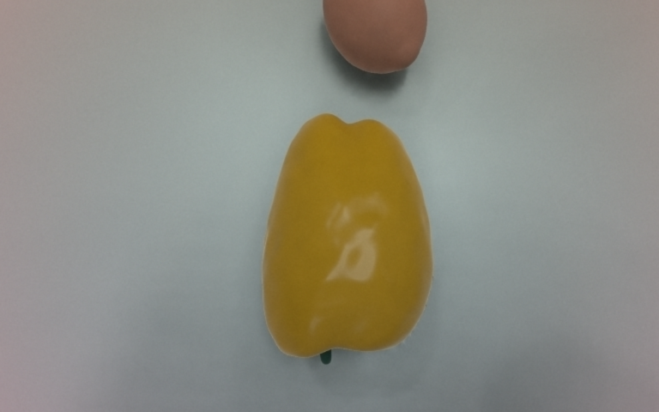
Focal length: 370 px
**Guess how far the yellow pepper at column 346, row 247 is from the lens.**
13.3cm.

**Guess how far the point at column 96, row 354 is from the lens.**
19.7cm.

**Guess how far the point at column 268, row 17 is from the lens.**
23.4cm.

